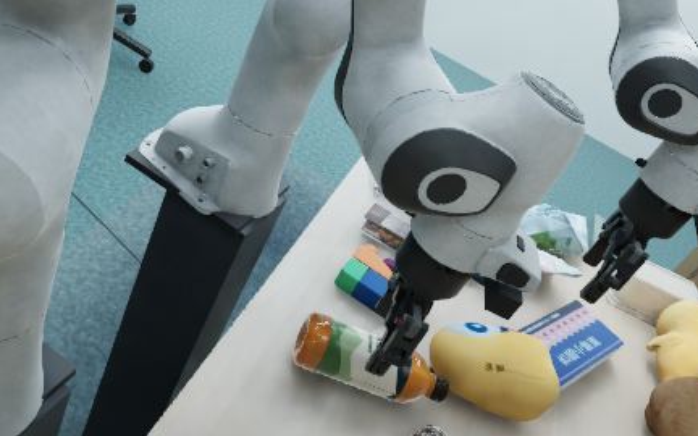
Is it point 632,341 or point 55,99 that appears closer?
point 55,99

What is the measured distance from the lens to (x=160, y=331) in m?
1.136

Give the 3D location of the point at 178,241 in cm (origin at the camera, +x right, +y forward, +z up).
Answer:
(-26.2, 103.0, -3.6)

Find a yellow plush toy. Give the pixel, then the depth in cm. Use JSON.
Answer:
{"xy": [679, 333], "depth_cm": 116.4}

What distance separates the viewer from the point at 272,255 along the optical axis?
6.952 ft

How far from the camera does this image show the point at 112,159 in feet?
6.999

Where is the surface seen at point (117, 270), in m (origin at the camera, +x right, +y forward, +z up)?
(-0.628, 1.797, -0.143)

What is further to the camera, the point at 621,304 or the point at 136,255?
the point at 136,255

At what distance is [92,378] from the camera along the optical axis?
1525 mm

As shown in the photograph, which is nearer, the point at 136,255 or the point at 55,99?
the point at 55,99

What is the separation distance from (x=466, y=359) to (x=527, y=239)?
23.0 cm

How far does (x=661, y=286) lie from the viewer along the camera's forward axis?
4.132 ft

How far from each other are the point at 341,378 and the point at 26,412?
355 mm

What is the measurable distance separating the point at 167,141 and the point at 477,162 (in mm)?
575

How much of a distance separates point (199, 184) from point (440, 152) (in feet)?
1.737

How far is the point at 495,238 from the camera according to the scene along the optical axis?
62.5cm

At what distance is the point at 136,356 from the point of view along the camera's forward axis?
3.902 ft

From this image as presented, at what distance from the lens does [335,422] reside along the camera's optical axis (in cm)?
79.3
